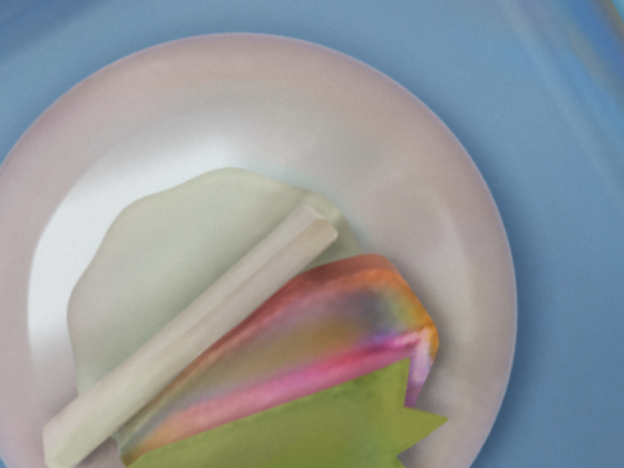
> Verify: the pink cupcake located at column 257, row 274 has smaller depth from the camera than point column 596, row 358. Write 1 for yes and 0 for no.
1
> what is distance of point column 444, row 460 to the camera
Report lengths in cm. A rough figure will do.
15 cm
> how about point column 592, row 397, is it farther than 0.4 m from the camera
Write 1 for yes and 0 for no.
0
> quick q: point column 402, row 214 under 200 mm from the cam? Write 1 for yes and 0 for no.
1
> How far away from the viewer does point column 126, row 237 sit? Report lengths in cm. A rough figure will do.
14 cm
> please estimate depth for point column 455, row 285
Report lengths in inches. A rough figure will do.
6 in
